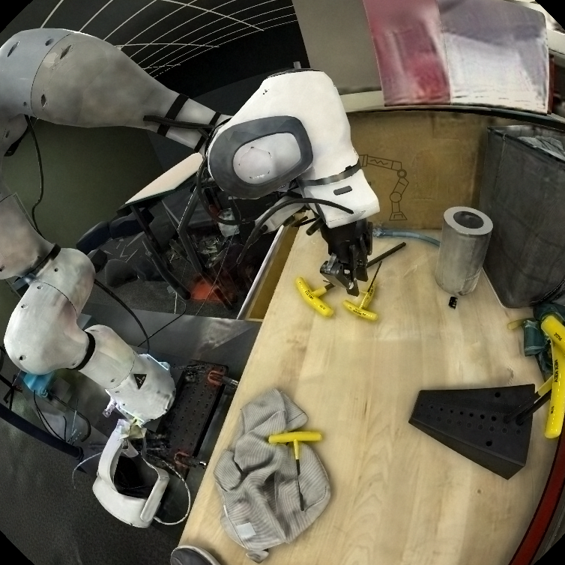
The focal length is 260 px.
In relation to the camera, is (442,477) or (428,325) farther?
(428,325)

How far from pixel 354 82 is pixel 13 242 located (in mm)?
1280

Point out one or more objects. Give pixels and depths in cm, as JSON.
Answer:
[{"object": "gray metal cylinder", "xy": [471, 237], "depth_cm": 35.9}, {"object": "white headset", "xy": [118, 480], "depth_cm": 37.1}, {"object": "gray cloth", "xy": [266, 486], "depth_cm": 29.7}]

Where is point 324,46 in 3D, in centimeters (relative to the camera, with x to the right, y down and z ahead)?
(18.1, -103.4, 79.9)

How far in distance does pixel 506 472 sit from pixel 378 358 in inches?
11.67

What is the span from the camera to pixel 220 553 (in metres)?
0.223

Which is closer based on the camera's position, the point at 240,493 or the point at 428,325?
the point at 240,493

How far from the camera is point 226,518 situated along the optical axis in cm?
24.5

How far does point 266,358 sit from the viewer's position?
1.559 ft

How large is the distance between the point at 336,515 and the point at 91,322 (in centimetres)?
91.0

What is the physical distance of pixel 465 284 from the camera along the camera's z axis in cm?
42.8

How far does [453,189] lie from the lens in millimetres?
521

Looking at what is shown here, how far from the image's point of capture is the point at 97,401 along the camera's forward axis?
0.591m

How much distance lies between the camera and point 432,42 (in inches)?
11.88

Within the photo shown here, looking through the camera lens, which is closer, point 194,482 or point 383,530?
point 383,530

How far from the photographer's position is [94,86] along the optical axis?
15.3 centimetres

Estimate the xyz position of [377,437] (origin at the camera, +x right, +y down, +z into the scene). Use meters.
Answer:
(0.139, 0.229, 0.318)

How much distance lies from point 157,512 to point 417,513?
19.80 inches
